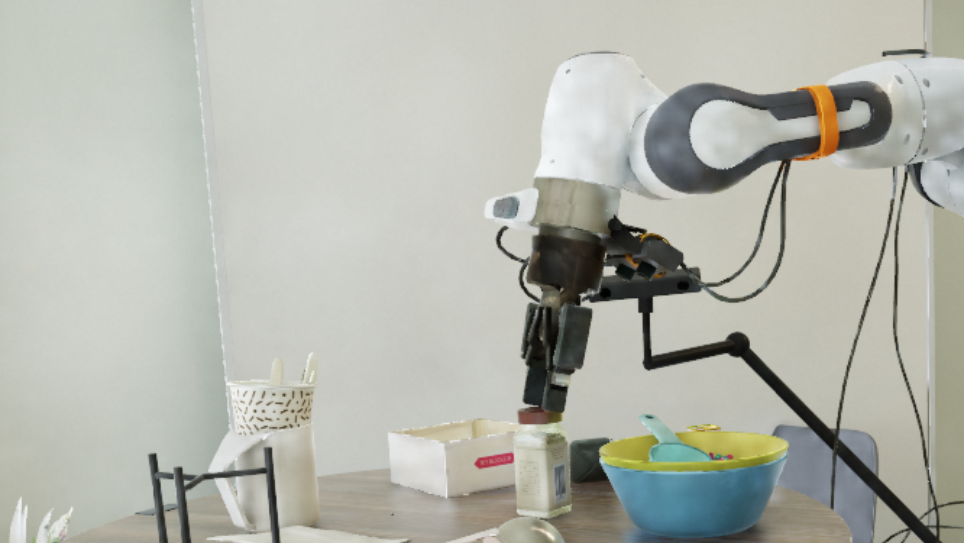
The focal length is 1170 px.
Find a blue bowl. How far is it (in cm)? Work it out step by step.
Pixel: (725, 508)
Edges: (619, 498), (771, 493)
Size in pixels = sqrt((771 - 619)^2 + (498 - 493)^2) = 152 px
Physical size ≈ 13.7 cm
Distance from the camera = focal length * physical size / size in pixels = 1170 * 13.7 / 152 = 105.5 cm
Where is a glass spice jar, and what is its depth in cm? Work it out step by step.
Pixel: (540, 497)
Edges: (540, 424), (544, 518)
Size in pixels = sqrt((544 - 540)^2 + (518 - 424)^2) = 94 px
Physical size ≈ 9.3 cm
Distance from the camera = focal length * physical size / size in pixels = 1170 * 9.3 / 94 = 115.8 cm
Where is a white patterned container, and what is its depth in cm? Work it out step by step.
Pixel: (265, 414)
Edges: (233, 408), (311, 408)
Size in pixels = 311 - 233 = 78 px
Physical size ≈ 7.5 cm
Distance from the camera = focal length * physical size / size in pixels = 1170 * 7.5 / 78 = 112.5 cm
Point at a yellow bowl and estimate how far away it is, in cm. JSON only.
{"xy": [775, 448], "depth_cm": 110.7}
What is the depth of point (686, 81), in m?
2.747
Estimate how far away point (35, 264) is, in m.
2.326
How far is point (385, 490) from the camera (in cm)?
134.2
